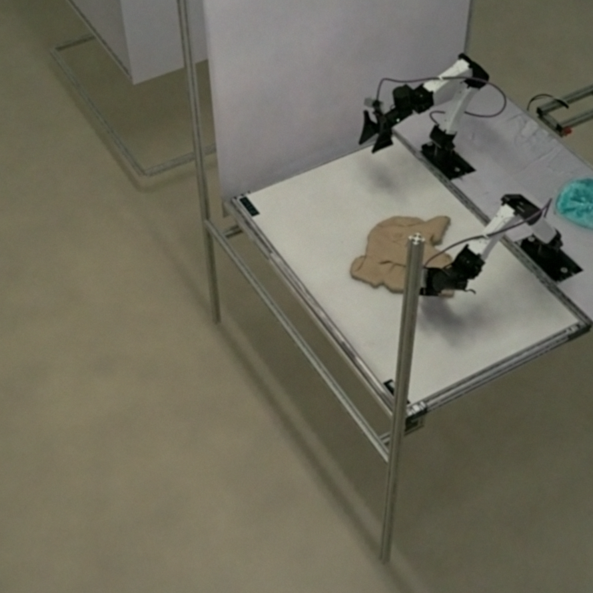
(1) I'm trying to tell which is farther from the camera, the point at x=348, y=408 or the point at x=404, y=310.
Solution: point at x=348, y=408
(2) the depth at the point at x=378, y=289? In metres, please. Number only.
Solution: 3.58
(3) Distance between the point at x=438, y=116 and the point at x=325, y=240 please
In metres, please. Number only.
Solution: 0.84
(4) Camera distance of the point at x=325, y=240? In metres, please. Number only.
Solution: 3.74
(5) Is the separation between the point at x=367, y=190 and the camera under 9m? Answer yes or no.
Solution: Yes.
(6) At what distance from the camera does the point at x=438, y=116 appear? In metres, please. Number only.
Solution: 4.19
